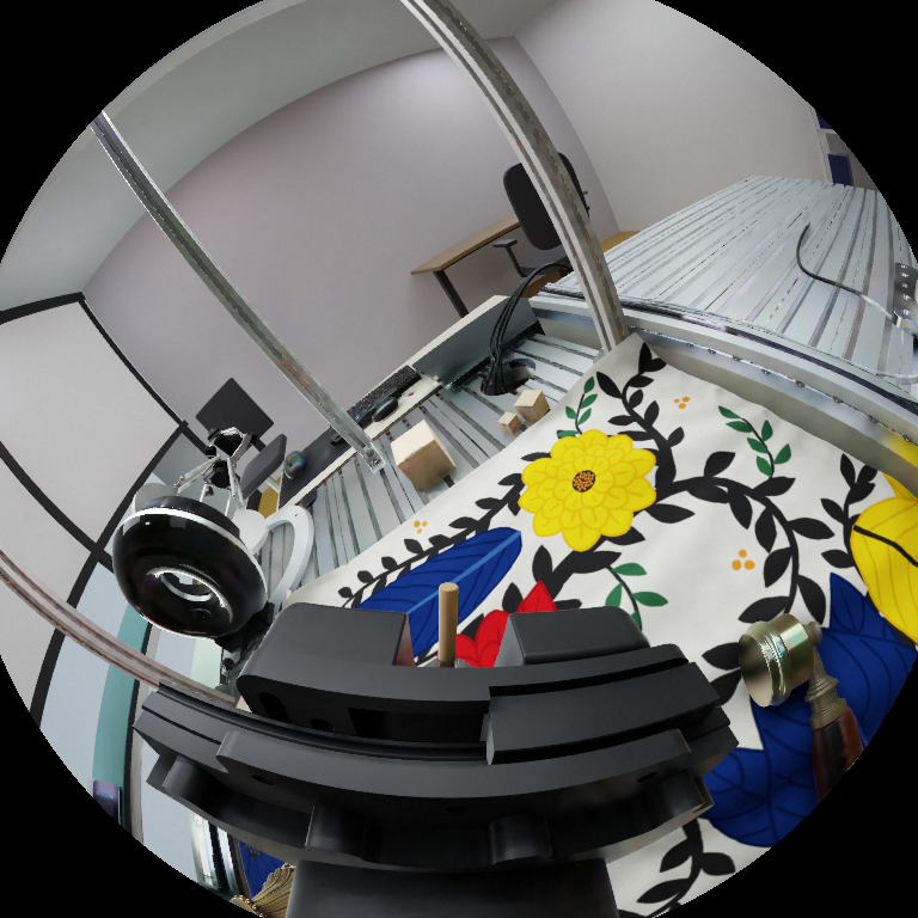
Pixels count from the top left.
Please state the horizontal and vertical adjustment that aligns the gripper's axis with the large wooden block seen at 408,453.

Left 0.050 meters, up 0.017 meters.

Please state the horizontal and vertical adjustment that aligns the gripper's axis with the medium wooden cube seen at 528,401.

Right 0.103 meters, up 0.083 meters.

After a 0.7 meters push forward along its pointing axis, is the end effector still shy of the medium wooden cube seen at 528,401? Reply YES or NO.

NO.

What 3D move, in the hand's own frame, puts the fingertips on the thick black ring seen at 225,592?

Left 0.287 meters, down 0.130 meters, forward 0.188 meters.

